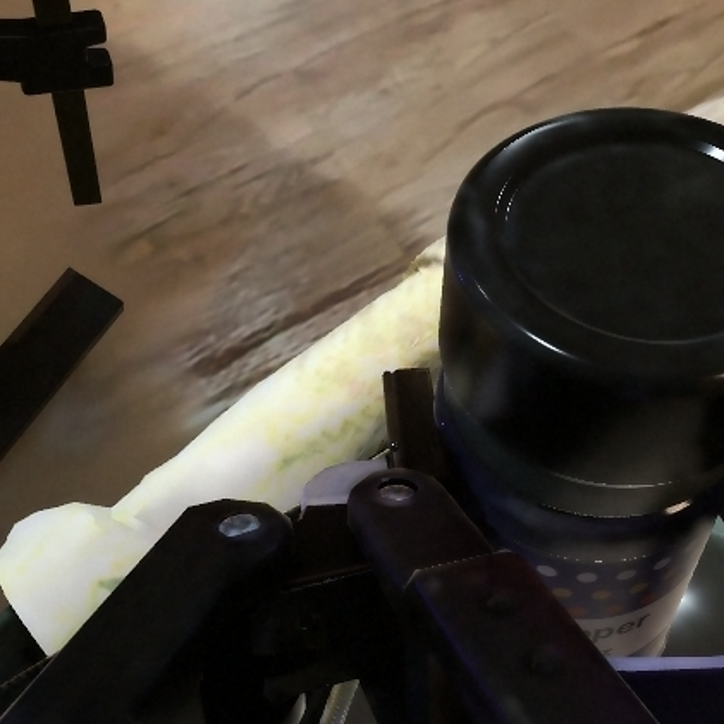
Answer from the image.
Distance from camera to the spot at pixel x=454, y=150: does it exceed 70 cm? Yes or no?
Yes
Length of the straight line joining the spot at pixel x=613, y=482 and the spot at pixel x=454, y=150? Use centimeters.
138.3 cm
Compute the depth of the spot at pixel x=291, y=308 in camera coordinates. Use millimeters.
1325 mm
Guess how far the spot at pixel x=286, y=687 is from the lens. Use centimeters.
12.1 cm
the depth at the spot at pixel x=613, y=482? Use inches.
4.8 in
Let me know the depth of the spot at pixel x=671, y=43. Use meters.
1.620 m
